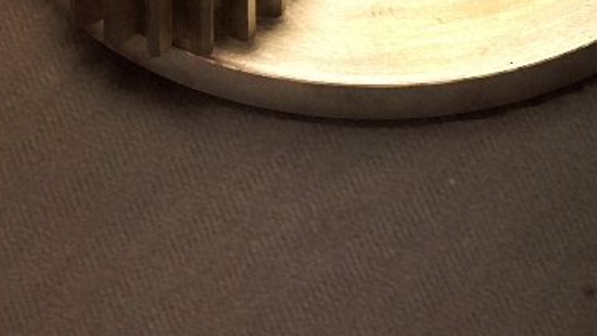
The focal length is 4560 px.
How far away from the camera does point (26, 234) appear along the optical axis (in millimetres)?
771

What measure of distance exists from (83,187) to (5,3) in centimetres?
5.0

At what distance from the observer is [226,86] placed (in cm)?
79.3

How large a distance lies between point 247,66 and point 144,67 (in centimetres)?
2.2

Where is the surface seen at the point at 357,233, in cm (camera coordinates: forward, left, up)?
(77.1, -1.0, -1.1)

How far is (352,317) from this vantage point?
757mm

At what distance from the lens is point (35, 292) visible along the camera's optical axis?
2.496 ft

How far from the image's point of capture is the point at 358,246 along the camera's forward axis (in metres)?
0.769

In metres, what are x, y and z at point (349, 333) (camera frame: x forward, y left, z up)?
(0.754, -0.008, -0.027)

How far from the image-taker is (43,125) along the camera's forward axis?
791 mm

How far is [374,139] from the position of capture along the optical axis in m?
0.788

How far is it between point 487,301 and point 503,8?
0.065 meters

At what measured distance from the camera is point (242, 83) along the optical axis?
791mm

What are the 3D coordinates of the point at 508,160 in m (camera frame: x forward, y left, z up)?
(0.785, -0.036, 0.001)

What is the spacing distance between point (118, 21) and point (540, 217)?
3.19 inches

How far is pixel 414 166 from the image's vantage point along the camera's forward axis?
0.783 meters

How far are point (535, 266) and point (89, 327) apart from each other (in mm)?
76

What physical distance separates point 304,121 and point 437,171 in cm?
2.6
